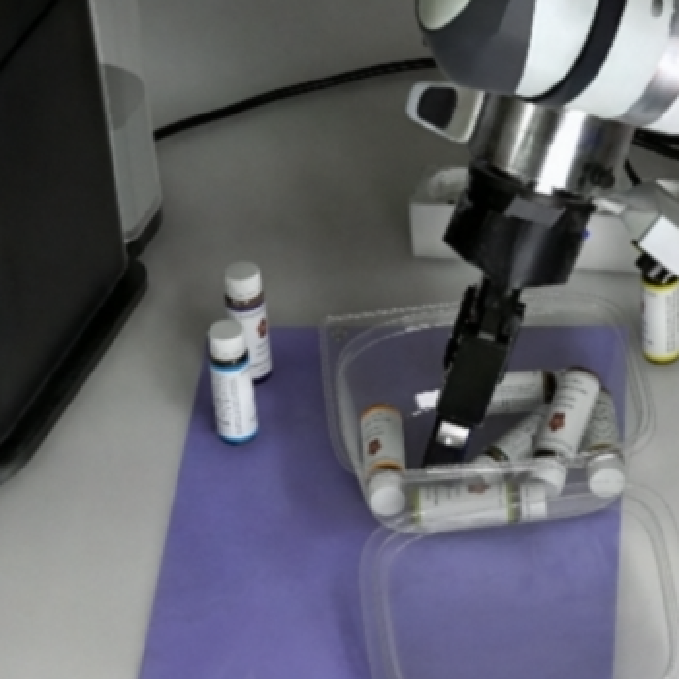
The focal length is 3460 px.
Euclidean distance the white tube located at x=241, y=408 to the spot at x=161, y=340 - 0.13 meters
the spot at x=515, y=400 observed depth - 2.03 meters
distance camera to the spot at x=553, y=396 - 2.00 meters
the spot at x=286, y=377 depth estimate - 2.09 meters
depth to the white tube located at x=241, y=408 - 2.02 meters
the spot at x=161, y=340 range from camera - 2.13 meters
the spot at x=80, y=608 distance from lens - 1.94 meters
